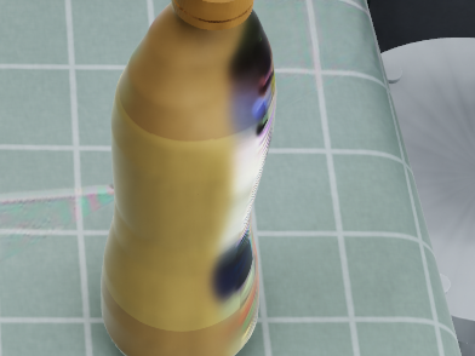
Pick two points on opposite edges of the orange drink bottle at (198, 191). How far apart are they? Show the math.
Physical size ≈ 5.7 cm
Edge pixels: (114, 184), (255, 196)
Size in the image = √((255 - 114)² + (196 - 184)²) = 142 px
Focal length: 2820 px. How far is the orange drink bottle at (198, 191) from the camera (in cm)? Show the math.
Depth = focal length × physical size / size in the image = 2820 × 5.7 / 142 = 113.2 cm
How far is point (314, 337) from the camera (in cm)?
123.1
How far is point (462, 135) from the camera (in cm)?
183.1
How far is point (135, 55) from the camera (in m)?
1.088
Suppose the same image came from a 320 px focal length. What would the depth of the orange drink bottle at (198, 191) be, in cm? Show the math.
Depth = focal length × physical size / size in the image = 320 × 5.7 / 142 = 12.8 cm
